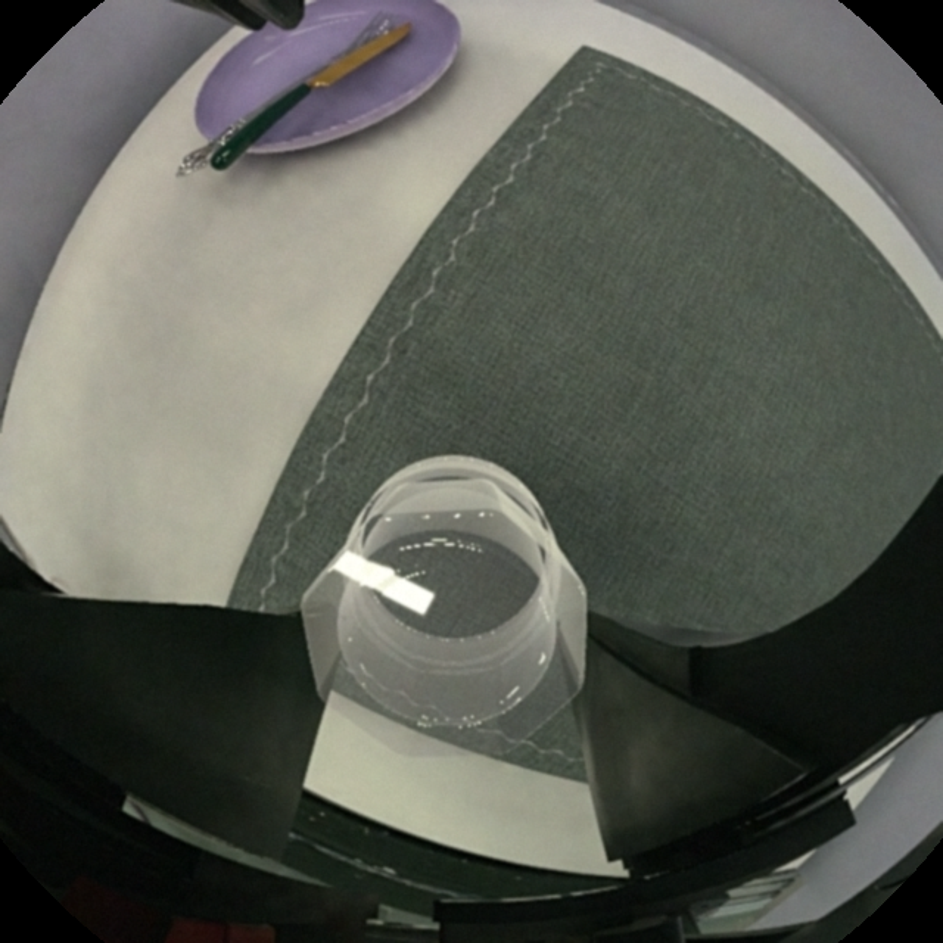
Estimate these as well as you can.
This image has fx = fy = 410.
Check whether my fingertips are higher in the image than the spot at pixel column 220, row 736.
Yes.
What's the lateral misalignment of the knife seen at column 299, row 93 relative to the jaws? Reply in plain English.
Roughly 10.1 cm left.
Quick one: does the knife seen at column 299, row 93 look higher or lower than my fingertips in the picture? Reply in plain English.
The knife seen at column 299, row 93 is higher in the picture.
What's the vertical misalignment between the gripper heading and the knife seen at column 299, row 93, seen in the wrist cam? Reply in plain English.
Just 21.1 cm up.
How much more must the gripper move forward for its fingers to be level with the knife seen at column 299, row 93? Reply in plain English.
18.1 cm.
